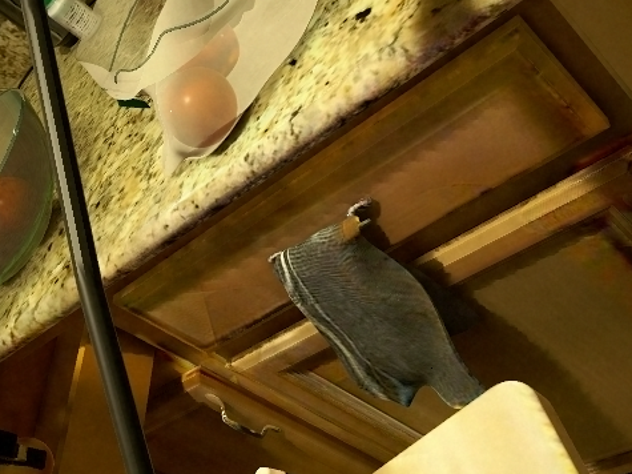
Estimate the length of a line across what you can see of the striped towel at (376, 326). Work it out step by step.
Real span: about 12.4 cm
Opposite edges: (338, 356), (436, 282)
Span in pixels = sqrt((436 - 338)^2 + (356 - 282)^2) = 123 px
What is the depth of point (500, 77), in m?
0.63
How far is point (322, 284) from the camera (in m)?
0.76
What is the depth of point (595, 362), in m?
0.95
